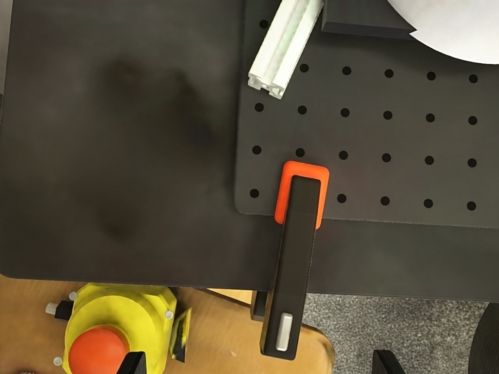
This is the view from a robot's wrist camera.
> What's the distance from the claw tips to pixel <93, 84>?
18.2 cm
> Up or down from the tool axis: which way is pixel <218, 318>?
down
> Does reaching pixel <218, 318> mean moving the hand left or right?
left
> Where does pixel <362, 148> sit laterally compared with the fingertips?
right by 6.2 cm
